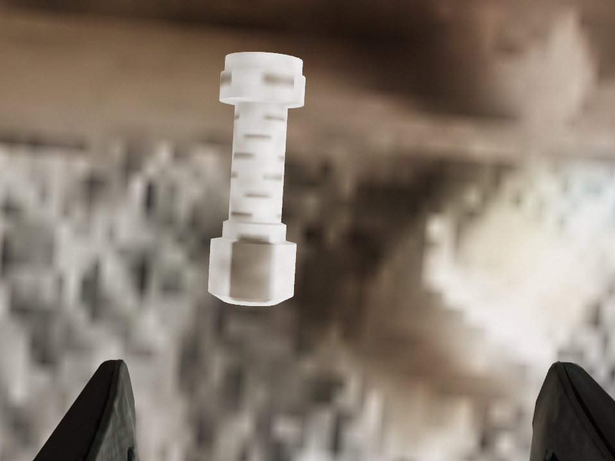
Estimate depth: pixel <271, 235>. (in cm) Digits only.
=> 16.4
Estimate depth: the white cylinder at <254, 241>. (in cm) Digits only.
=> 16.3
Estimate depth: pixel <264, 174>. (in cm) Digits only.
=> 16.3
Estimate depth: pixel <554, 366>. (in cm) Digits only.
=> 11.3
Estimate depth: pixel <241, 211>. (in cm) Digits only.
=> 16.4
